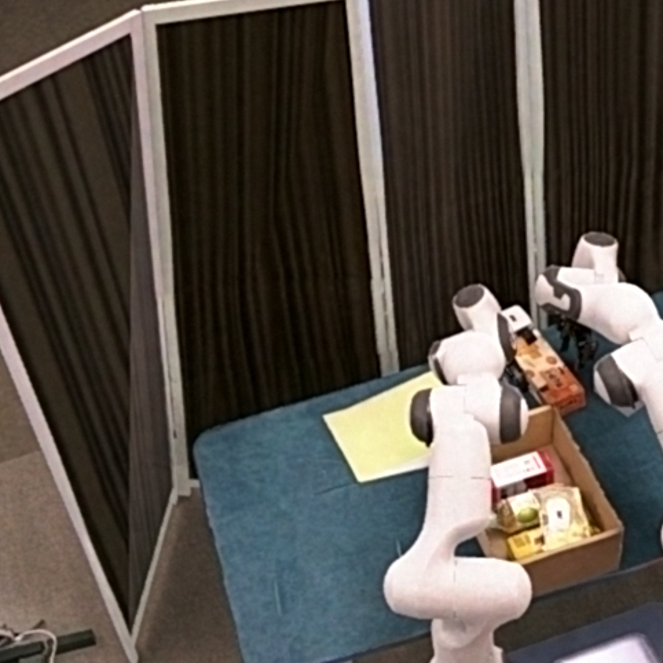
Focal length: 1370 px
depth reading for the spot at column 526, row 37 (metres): 3.22
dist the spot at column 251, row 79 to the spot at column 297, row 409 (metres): 0.82
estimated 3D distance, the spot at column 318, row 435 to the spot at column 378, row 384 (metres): 0.20
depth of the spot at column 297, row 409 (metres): 3.22
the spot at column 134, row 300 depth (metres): 3.01
